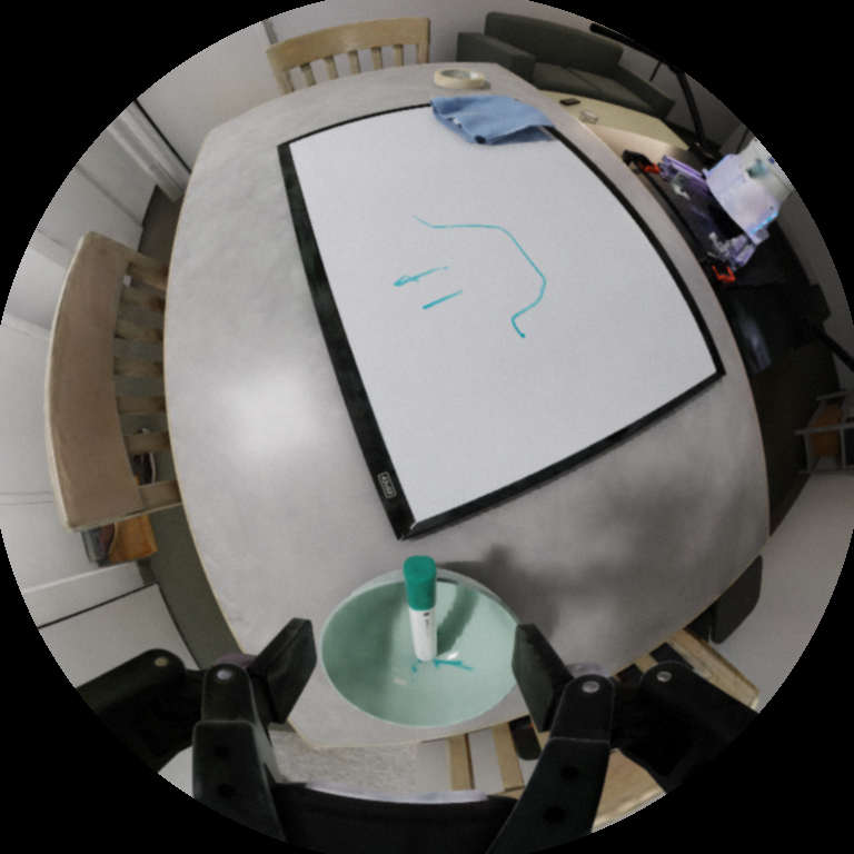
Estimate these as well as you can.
**Question:** distance from fingertips to the surface at (232, 466)?
**Answer:** 25.0 cm

**Question:** does the white board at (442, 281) fall within 17 cm of gripper tips
Write 1 for yes and 0 for no.
**Answer:** 0

**Question:** The chair at (97, 475), left or right of the fingertips, and how much?
**Answer:** 33.7 cm left

